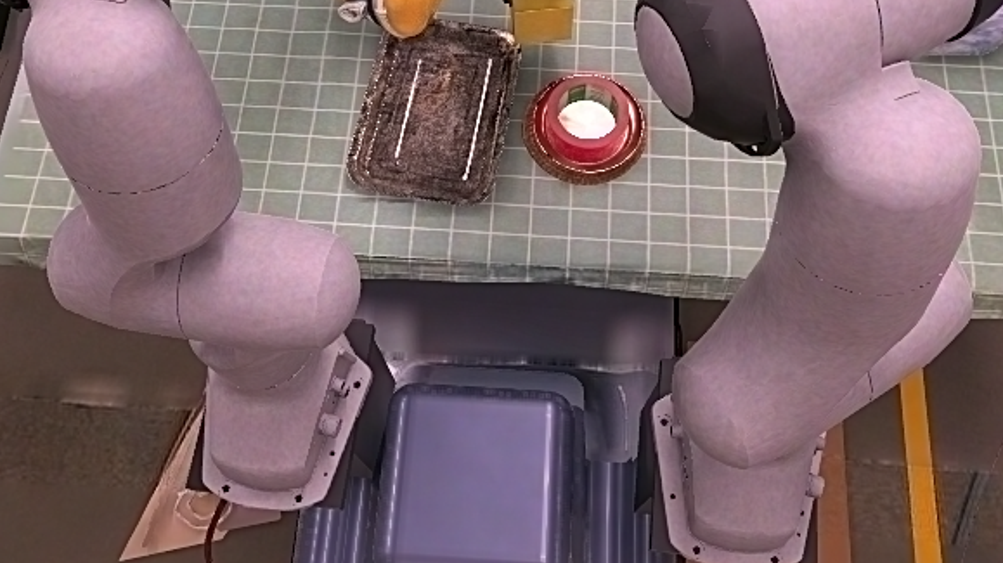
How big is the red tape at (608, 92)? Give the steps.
Actual size ~ 11.0 cm
Edges: (588, 74), (588, 162)
Size in the image = 162 - 74 = 88 px
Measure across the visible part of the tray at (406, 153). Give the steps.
Actual size ~ 18.6 cm
Edges: (365, 95), (507, 125)
Size in the image = sqrt((507 - 365)**2 + (125 - 95)**2) = 145 px
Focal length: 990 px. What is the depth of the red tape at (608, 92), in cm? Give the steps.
Depth = focal length * actual size / size in the image = 990 * 11.0 / 88 = 123.8 cm
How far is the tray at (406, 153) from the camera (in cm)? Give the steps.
Depth = focal length * actual size / size in the image = 990 * 18.6 / 145 = 127.0 cm
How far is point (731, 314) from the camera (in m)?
0.730
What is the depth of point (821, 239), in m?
0.575
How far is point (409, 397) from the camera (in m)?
1.089
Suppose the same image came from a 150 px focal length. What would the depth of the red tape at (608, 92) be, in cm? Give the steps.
Depth = focal length * actual size / size in the image = 150 * 11.0 / 88 = 18.8 cm
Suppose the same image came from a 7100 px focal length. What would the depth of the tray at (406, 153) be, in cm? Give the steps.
Depth = focal length * actual size / size in the image = 7100 * 18.6 / 145 = 910.8 cm
